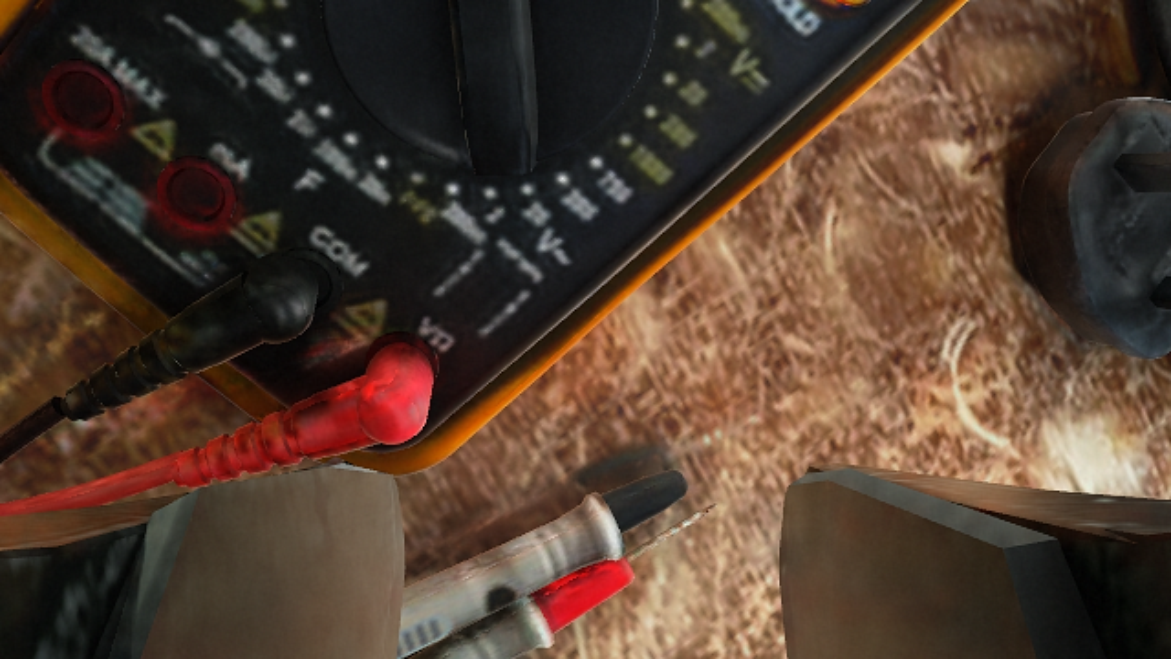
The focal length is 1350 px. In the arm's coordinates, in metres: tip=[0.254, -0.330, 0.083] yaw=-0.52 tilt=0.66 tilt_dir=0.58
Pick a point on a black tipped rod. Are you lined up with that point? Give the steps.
Black tipped rod: at (595, 526)
Spot straight below the gripper: (371, 341)
Offset right in the image: about 0.042 m
Offset up in the image: about -0.035 m
Image right, in the arm's axes = (cos(yaw), sin(yaw)) = (cos(-0.52), sin(-0.52)) = (0.868, -0.497)
Image up, in the arm's axes = (-sin(yaw), cos(yaw)) = (0.497, 0.868)
Move = offset right * image right + offset up * image up = 0.042 * (0.868, -0.497) + (-0.035) * (0.497, 0.868) = (0.019, -0.051) m
Target = tip + move = (0.254, -0.330) + (0.019, -0.051) = (0.273, -0.381) m
Length of the move = sqrt(0.019^2 + (-0.051)^2) = 0.054 m
Lined up (within 0.02 m)? 0.054 >= 0.02, so no
